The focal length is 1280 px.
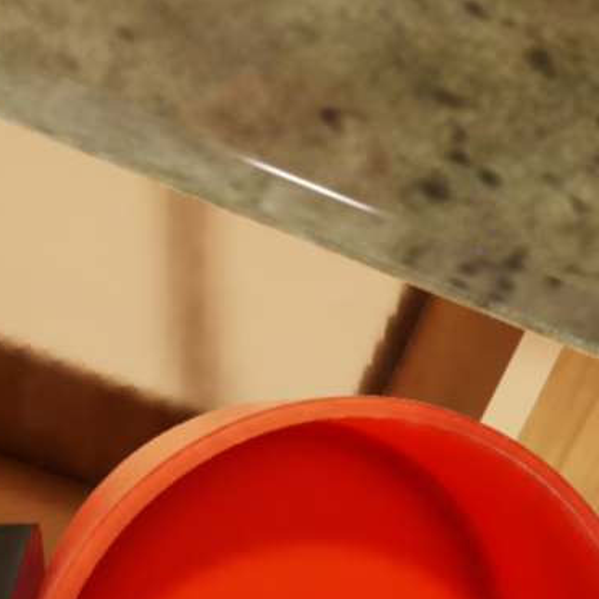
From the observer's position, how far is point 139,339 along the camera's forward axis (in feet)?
1.287

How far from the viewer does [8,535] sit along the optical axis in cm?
12.0

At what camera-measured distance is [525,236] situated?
0.193 meters

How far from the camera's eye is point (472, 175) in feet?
0.621

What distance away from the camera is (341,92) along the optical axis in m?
0.185

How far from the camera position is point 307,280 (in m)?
0.389

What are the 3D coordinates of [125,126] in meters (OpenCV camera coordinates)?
(-0.025, -0.025, 0.185)

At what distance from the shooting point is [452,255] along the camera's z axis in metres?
0.194

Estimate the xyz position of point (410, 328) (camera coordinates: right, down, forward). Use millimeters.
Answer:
(34, 9, 395)

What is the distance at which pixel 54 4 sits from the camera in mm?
179

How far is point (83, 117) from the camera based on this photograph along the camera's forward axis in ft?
0.607

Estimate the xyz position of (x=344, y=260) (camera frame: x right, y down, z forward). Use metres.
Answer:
(0.014, -0.012, 0.387)
